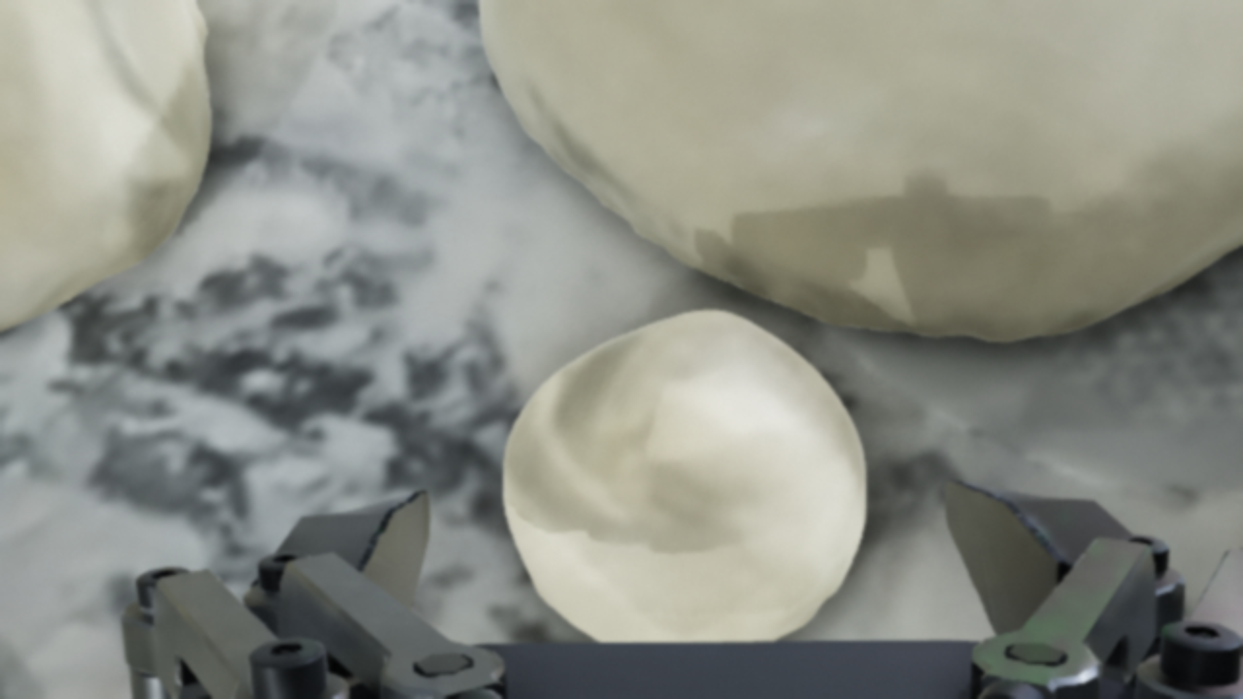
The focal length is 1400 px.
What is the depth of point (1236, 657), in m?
0.12
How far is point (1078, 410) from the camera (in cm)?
26.1
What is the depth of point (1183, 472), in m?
0.26
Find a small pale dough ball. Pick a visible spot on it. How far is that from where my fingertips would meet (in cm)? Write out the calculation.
Where the fingertips would meet: pixel (685, 496), depth ≈ 23.5 cm
Small pale dough ball: pixel (704, 416), depth ≈ 22.4 cm
Ahead = object depth - fingertip depth = 22.4 - 23.5 = -1.1 cm
Right of the fingertips ≈ 0.2 cm
Down from the fingertips ≈ -1.4 cm
Straight-line distance = √(ahead² + right² + down²) = √((-1.1)² + 0.2² + (-1.4)²) = 1.8 cm
